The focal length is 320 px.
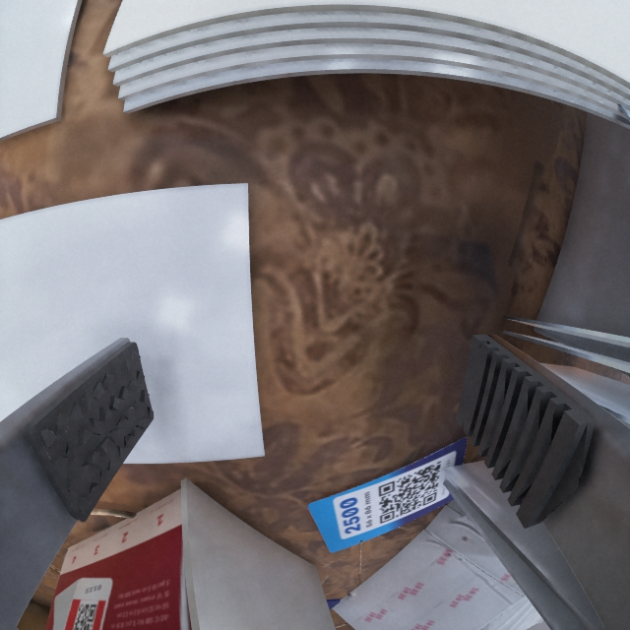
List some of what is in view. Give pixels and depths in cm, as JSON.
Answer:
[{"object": "white sheets", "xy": [142, 94], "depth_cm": 6.3}, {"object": "blue qr card", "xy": [344, 525], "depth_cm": 13.9}]

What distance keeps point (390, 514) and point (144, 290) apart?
160mm

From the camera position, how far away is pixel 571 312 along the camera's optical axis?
4.55 inches

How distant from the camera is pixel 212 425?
10.3 centimetres

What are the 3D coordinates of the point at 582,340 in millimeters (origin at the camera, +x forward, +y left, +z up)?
(107, -121, -11)

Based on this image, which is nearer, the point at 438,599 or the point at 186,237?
the point at 186,237

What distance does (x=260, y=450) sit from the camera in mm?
111

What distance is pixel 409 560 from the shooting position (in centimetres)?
16.2

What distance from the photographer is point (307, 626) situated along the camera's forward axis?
0.288ft

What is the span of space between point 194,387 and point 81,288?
49mm

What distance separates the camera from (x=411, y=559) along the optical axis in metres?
0.161

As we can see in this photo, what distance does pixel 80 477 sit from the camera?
41mm

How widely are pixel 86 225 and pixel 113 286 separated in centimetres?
2.1

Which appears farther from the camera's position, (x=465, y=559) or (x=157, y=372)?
(x=465, y=559)

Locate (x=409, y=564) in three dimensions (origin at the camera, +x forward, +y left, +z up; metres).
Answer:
(0.161, -0.064, -0.169)

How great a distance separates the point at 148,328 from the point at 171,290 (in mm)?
14

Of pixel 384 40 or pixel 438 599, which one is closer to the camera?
pixel 384 40

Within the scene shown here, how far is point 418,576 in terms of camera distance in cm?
15.4
